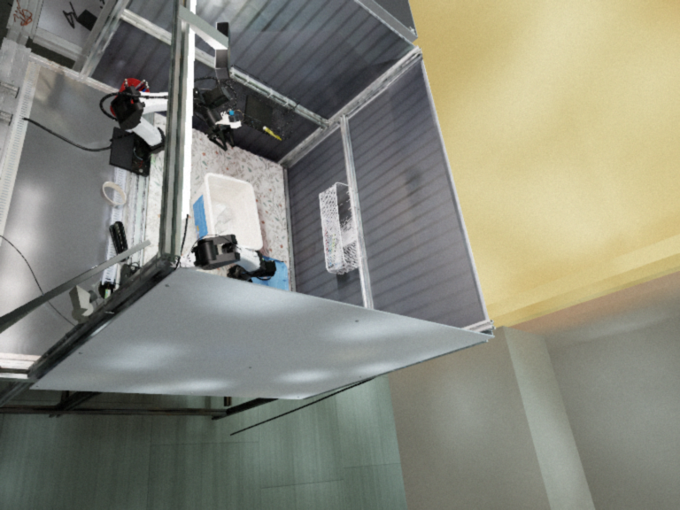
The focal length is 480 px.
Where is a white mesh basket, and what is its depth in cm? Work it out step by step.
Position in the image: (331, 222)
Endpoints: (335, 184), (344, 273)
Size in the image = √((344 - 335)² + (273 - 184)²) = 89 px
True size ≈ 39.3 cm
Distance = focal length × true size / size in the image = 480 × 39.3 / 89 = 212.0 cm
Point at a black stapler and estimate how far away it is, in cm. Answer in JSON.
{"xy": [122, 246], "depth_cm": 173.6}
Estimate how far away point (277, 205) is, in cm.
244.4
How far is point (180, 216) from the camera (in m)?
0.886
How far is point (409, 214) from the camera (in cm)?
188.1
